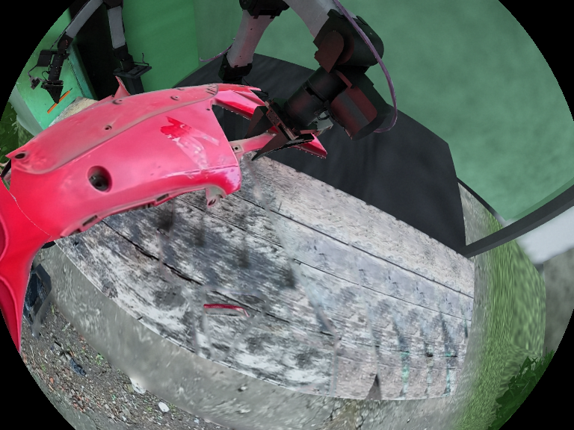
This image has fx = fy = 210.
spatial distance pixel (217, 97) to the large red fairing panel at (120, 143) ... 25cm
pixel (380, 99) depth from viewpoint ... 23cm
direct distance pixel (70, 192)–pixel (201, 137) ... 20cm
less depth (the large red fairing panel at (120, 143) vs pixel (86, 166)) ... pixel (86, 166)
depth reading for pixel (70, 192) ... 12cm
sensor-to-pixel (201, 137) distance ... 27cm
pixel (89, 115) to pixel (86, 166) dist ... 10cm
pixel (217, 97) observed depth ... 36cm
